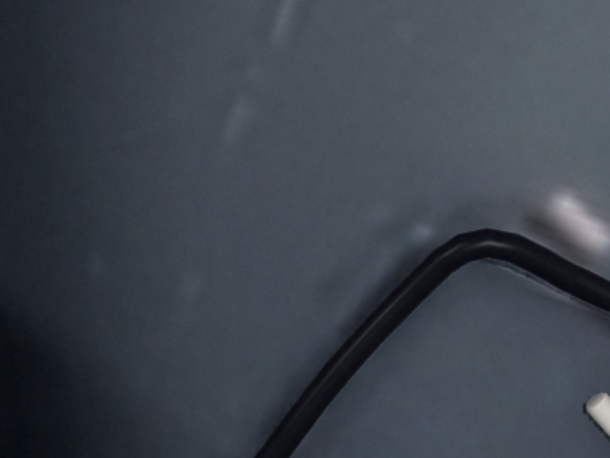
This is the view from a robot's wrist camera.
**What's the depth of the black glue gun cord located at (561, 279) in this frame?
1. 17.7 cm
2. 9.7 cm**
1

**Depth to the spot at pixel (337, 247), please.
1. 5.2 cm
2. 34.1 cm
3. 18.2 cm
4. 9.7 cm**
3

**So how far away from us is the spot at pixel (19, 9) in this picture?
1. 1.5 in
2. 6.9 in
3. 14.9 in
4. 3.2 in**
2

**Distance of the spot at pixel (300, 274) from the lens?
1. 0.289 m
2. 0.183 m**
2

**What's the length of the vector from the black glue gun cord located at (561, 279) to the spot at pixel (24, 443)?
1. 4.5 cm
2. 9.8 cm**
2

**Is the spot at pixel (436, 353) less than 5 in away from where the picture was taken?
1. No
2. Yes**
1

